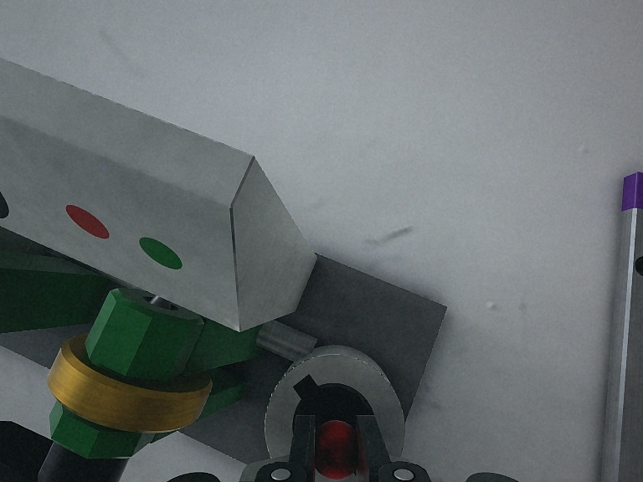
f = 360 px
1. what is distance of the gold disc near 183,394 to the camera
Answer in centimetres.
In camera coordinates, the gold disc near 183,394 has a depth of 10.7 cm.
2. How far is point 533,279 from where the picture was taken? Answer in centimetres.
Along the camera's viewing axis, point 533,279 is 19.1 cm out.
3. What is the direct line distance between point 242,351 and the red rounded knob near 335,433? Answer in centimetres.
The Euclidean distance from point 242,351 to the red rounded knob near 335,433 measures 5.8 cm.
